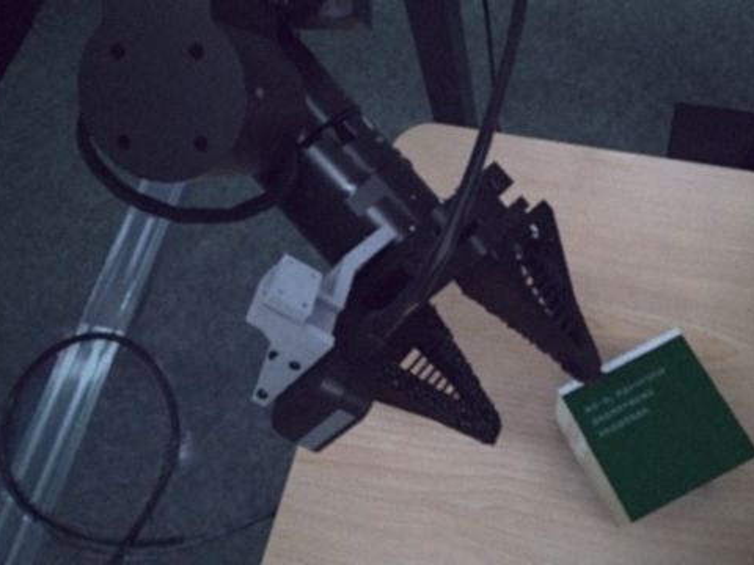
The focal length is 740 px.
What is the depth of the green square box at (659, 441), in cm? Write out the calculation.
Real size ≈ 7.5 cm
Opposite edges: (615, 358), (687, 492)
Apparent size = √((687 - 615)² + (492 - 358)²) = 152 px
Depth = focal length · real size / apparent size = 740 · 7.5 / 152 = 36.5 cm
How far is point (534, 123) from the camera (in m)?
1.235
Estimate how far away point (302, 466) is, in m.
0.472
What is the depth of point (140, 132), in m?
0.236
